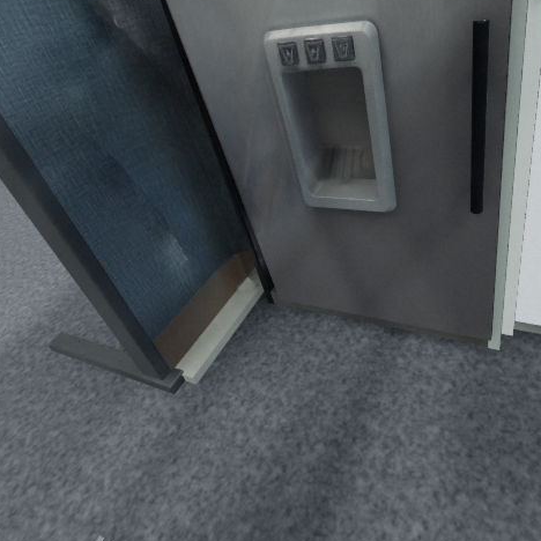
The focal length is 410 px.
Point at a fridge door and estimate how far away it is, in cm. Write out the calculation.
Location: (386, 108)
Edge pixels: (195, 77), (506, 97)
Apparent span = sqrt((506 - 195)^2 + (97 - 77)^2) = 312 px
Real span ≈ 32.2 cm
Depth = focal length * real span / apparent span = 410 * 32.2 / 312 = 42.3 cm
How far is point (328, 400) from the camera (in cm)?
52.4
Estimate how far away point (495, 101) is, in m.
0.35
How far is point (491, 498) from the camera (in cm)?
40.5
